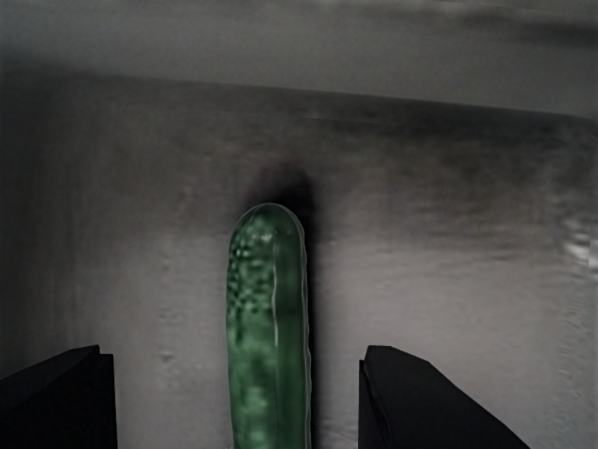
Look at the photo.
A string stretched from the point at 33,316 to the green cucumber at 266,277 would measure 59mm.
The camera sees the green cucumber at 266,277 at a depth of 101mm.
The camera depth at the point at 69,57 is 83mm.
Looking through the camera, the point at 546,174 is about 114mm away.
From the viewpoint of this photo, the point at 582,296 is 114mm away.
The straight-line distance between the point at 582,296 and the point at 238,215 is 86mm.
